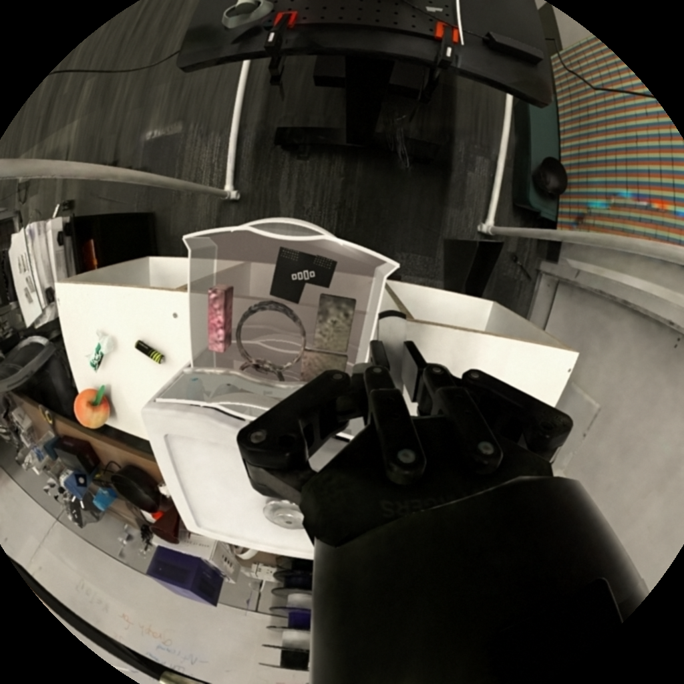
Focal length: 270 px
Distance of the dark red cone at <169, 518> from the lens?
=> 20.3 in
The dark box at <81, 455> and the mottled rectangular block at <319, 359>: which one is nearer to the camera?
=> the mottled rectangular block
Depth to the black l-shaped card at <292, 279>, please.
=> 8.4 in
